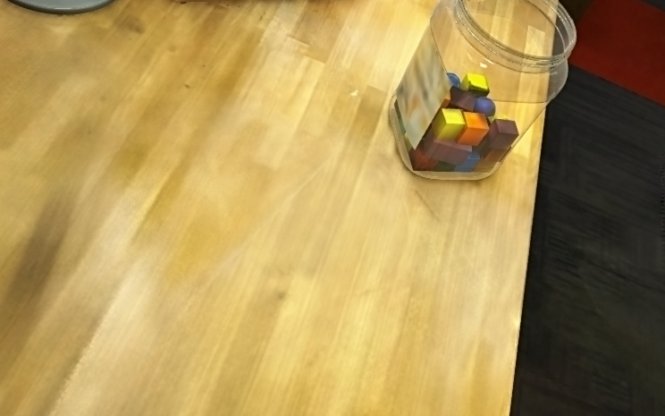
The clear plastic jar at pixel x=469, y=72 has a depth from the camera of 56.5 centimetres.
The depth of pixel x=29, y=220 is 54.7 centimetres.
Pixel x=244, y=335 sits 54.0 centimetres from the camera.
For pixel x=281, y=373 versus pixel x=446, y=186, the deeper object is pixel x=446, y=186.
